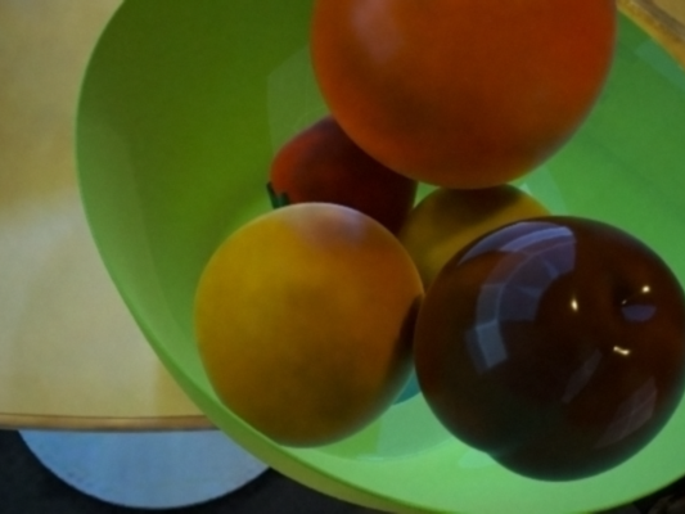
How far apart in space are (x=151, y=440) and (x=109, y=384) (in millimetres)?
1081

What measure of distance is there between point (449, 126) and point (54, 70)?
0.528 feet

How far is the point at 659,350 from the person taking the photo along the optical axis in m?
0.117

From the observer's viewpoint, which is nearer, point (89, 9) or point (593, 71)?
point (593, 71)

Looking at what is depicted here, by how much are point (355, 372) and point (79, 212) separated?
0.117m

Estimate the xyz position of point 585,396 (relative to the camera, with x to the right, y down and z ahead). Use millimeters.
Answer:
(42, 24, 115)

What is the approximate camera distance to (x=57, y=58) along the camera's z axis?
238 mm

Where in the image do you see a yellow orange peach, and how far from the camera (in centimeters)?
(285, 307), 13.8 centimeters

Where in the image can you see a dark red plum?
(576, 333)

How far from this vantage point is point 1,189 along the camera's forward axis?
206 millimetres

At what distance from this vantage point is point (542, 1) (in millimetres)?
133

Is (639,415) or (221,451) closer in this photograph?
(639,415)

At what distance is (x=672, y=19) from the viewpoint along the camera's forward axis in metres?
0.241

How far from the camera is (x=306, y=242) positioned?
146 millimetres

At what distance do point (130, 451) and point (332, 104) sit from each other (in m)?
1.142

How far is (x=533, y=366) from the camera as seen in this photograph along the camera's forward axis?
0.375 ft

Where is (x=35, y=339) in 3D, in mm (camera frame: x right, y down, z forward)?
(-86, 23, 185)

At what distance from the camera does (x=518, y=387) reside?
116 millimetres

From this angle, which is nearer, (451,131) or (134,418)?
(451,131)
